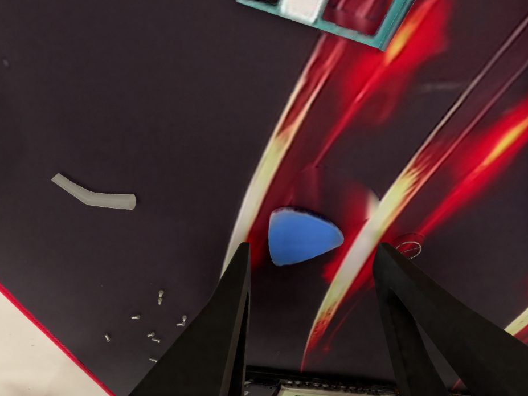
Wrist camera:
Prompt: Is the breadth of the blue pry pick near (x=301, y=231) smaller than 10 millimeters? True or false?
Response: false

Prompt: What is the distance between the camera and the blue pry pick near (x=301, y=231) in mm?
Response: 117 millimeters

